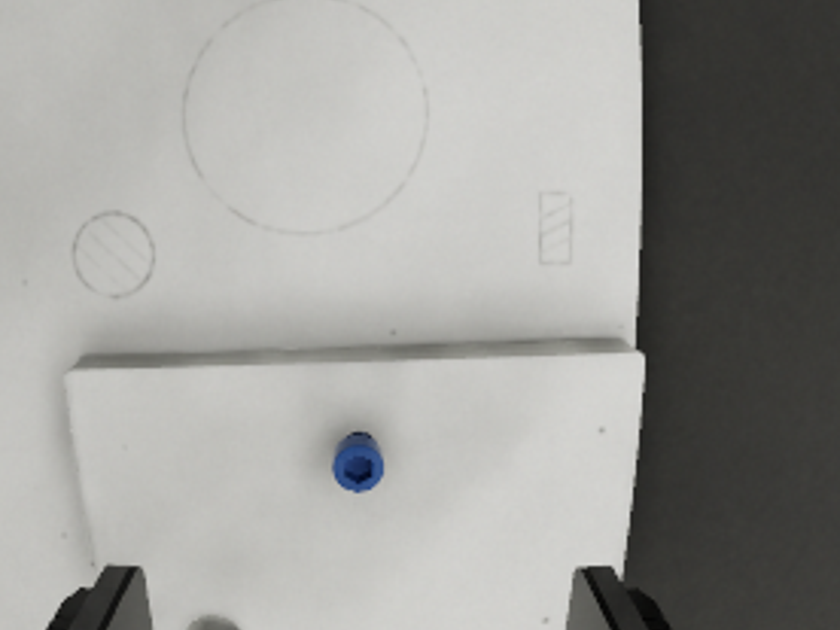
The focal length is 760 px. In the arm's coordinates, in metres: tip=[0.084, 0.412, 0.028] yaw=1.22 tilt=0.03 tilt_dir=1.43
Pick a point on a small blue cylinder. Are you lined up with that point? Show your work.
Small blue cylinder: at (348, 455)
Where the gripper would land: (353, 496)
Offset right in the picture ≈ -0.002 m
Offset up in the picture ≈ 0.017 m
Picture right, in the arm's axes = (cos(yaw), sin(yaw)) = (cos(1.22), sin(1.22)) = (0.344, 0.939)
Picture up, in the arm's axes = (-sin(yaw), cos(yaw)) = (-0.939, 0.344)
Move = offset right × picture right + offset up × picture up = -0.002 × (0.344, 0.939) + 0.017 × (-0.939, 0.344) = (-0.017, 0.004) m
Target = tip + move = (0.084, 0.412) + (-0.017, 0.004) = (0.067, 0.416) m
Distance to move = √((-0.017)² + 0.004²) = 0.017 m
Lined up (within 0.02 m)? 0.017 < 0.02, so yes
